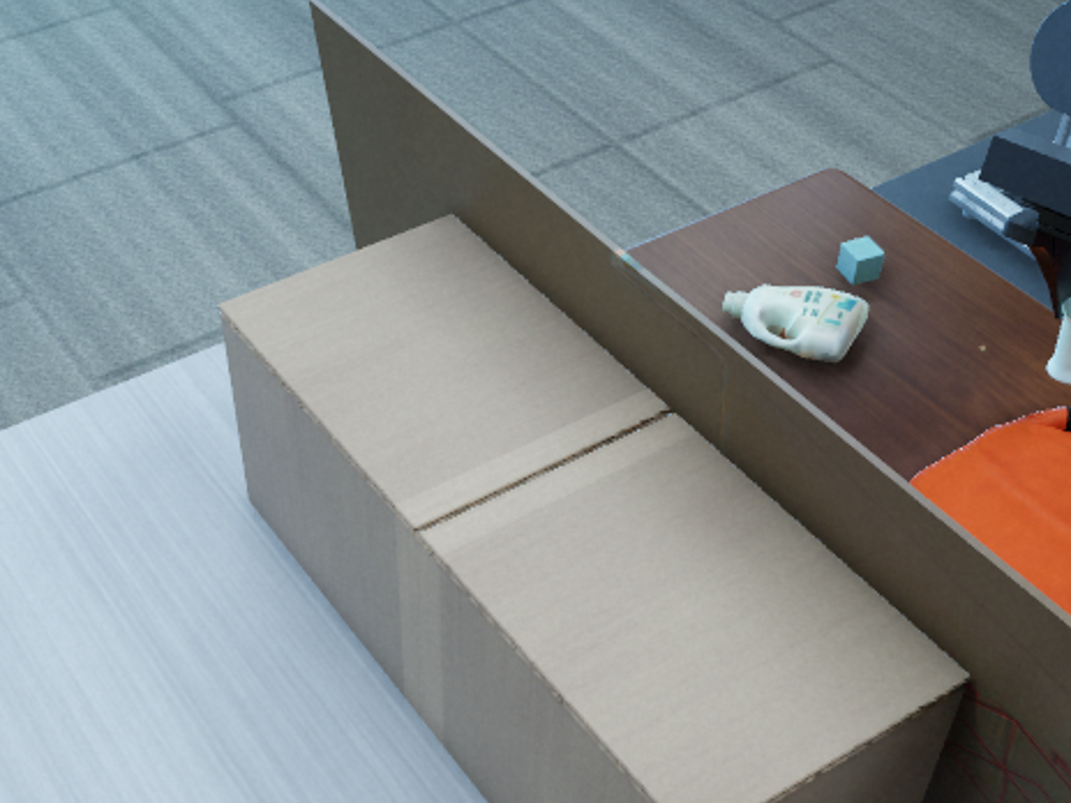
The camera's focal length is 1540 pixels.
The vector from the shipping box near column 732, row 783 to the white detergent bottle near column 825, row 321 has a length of 0.428 metres.
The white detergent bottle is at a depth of 1.055 metres.
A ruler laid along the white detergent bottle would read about 0.097 metres.
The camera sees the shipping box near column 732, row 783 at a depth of 0.749 metres.
